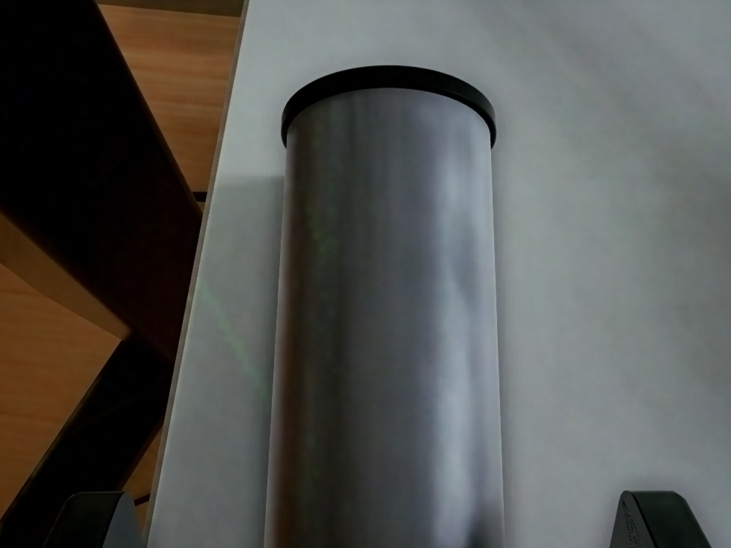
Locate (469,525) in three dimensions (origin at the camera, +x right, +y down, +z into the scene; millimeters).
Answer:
(12, 30, 92)

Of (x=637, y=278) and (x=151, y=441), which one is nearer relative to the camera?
(x=637, y=278)

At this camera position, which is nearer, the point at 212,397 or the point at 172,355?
the point at 212,397

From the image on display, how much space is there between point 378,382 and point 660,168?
0.245 feet

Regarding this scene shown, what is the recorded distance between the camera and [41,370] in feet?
2.835

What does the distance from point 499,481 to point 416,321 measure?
2.4cm

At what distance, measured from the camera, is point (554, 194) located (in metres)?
0.137

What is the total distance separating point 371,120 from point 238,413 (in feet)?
0.171

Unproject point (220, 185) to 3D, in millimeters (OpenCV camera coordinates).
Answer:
(-26, -16, 138)

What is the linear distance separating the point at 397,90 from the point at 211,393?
57mm

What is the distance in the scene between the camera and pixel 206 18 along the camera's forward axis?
40.23 inches

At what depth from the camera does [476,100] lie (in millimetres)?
111

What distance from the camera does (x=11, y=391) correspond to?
2.811 ft

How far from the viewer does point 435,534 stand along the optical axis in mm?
89

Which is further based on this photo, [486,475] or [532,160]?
[532,160]

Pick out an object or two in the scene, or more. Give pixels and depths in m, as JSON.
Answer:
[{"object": "salt shaker", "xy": [396, 187], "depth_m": 0.102}]

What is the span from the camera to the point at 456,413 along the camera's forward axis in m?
0.095

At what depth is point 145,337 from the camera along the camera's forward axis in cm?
61.5
